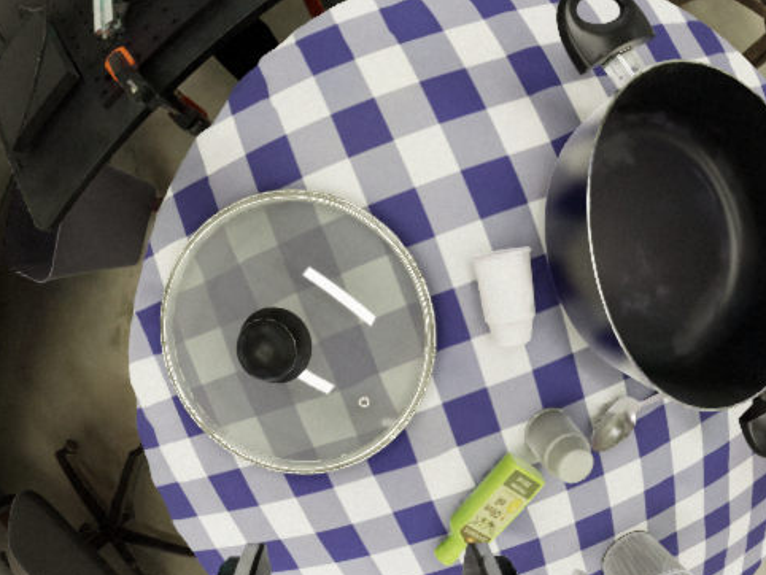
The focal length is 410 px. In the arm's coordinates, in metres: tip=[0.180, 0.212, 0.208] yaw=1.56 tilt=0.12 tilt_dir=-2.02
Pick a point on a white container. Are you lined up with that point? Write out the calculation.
White container: at (496, 270)
Where the gripper would land: (391, 397)
Error right in the image ≈ 0.074 m
Error up in the image ≈ 0.100 m
Image right, in the arm's axes = (cos(yaw), sin(yaw)) = (cos(1.56), sin(1.56)) = (0.011, 1.000)
Image up, in the arm's axes = (-sin(yaw), cos(yaw)) = (-1.000, 0.011)
Move = error right × image right + error up × image up = 0.074 × (0.011, 1.000) + 0.100 × (-1.000, 0.011) = (-0.099, 0.075) m
Target = tip + move = (0.180, 0.212) + (-0.099, 0.075) = (0.081, 0.287) m
Distance to move = √((-0.099)² + 0.075²) = 0.124 m
Lined up (within 0.02 m)? 0.124 ≥ 0.02, so no
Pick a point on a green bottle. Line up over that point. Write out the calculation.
Green bottle: at (506, 482)
Where the gripper would land: (391, 397)
Error right in the image ≈ 0.097 m
Error up in the image ≈ -0.071 m
Image right, in the arm's axes = (cos(yaw), sin(yaw)) = (cos(1.56), sin(1.56)) = (0.011, 1.000)
Image up, in the arm's axes = (-sin(yaw), cos(yaw)) = (-1.000, 0.011)
Move = error right × image right + error up × image up = 0.097 × (0.011, 1.000) + (-0.071) × (-1.000, 0.011) = (0.072, 0.096) m
Target = tip + move = (0.180, 0.212) + (0.072, 0.096) = (0.252, 0.308) m
Distance to move = √(0.072² + 0.096²) = 0.120 m
Lined up before the move (within 0.02 m)? 0.120 ≥ 0.02, so no
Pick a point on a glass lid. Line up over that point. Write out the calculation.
Glass lid: at (255, 345)
Where the gripper would land: (391, 397)
Error right in the image ≈ -0.093 m
Error up in the image ≈ 0.048 m
Image right, in the arm's axes = (cos(yaw), sin(yaw)) = (cos(1.56), sin(1.56)) = (0.011, 1.000)
Image up, in the arm's axes = (-sin(yaw), cos(yaw)) = (-1.000, 0.011)
Move = error right × image right + error up × image up = -0.093 × (0.011, 1.000) + 0.048 × (-1.000, 0.011) = (-0.049, -0.092) m
Target = tip + move = (0.180, 0.212) + (-0.049, -0.092) = (0.131, 0.120) m
Distance to move = √((-0.049)² + (-0.092)²) = 0.104 m
Lined up before the move (within 0.02 m)? 0.104 ≥ 0.02, so no
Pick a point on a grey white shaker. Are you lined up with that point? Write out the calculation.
Grey white shaker: at (563, 461)
Where the gripper would land: (391, 397)
Error right in the image ≈ 0.127 m
Error up in the image ≈ -0.033 m
Image right, in the arm's axes = (cos(yaw), sin(yaw)) = (cos(1.56), sin(1.56)) = (0.011, 1.000)
Image up, in the arm's axes = (-sin(yaw), cos(yaw)) = (-1.000, 0.011)
Move = error right × image right + error up × image up = 0.127 × (0.011, 1.000) + (-0.033) × (-1.000, 0.011) = (0.034, 0.127) m
Target = tip + move = (0.180, 0.212) + (0.034, 0.127) = (0.214, 0.339) m
Distance to move = √(0.034² + 0.127²) = 0.131 m
Lined up (within 0.02 m)? 0.131 ≥ 0.02, so no
